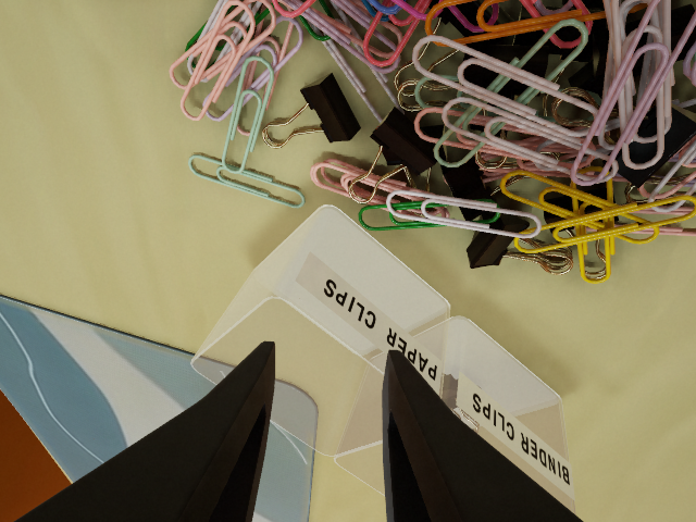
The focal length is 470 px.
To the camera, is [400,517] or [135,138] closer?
[400,517]

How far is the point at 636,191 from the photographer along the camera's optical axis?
0.476 feet

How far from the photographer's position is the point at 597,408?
21.6 centimetres

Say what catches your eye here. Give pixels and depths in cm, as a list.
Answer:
- binder clip (319, 97): 14.7 cm

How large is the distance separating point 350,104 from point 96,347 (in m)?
0.259

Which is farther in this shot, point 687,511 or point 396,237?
point 687,511

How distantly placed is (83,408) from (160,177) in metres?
0.294

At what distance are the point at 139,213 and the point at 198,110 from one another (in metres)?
0.071

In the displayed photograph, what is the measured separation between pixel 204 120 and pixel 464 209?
3.92 inches

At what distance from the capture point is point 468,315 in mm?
200

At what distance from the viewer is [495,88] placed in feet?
0.390

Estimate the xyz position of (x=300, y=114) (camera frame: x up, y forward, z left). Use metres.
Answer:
(0.050, 0.160, 0.016)

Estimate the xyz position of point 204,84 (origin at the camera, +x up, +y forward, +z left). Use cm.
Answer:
(6.2, 16.2, 5.0)

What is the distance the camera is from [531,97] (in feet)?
0.386

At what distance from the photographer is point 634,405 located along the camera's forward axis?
208 mm

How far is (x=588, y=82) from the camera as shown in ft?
0.399

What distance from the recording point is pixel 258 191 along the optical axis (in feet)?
0.605

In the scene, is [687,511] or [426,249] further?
[687,511]
